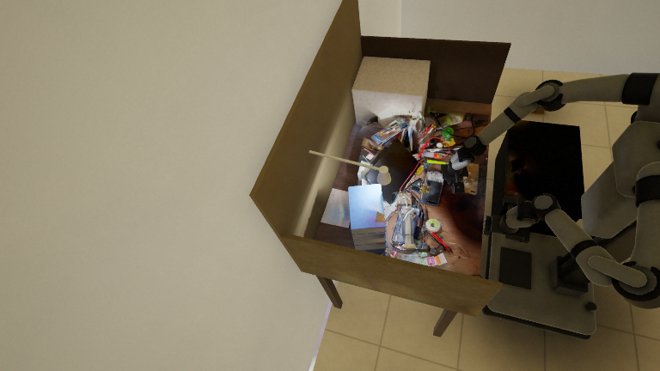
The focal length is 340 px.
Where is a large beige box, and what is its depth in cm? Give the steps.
Location: (403, 84)
Opposite edges: (351, 89), (426, 97)
Apparent size = sqrt((426 - 351)^2 + (97 - 89)^2) = 75 px
Real size: about 36.4 cm
Distance = focal length * real size / apparent size = 340 * 36.4 / 75 = 165.0 cm
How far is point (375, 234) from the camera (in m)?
1.290
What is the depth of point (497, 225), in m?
1.132
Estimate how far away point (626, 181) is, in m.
0.942
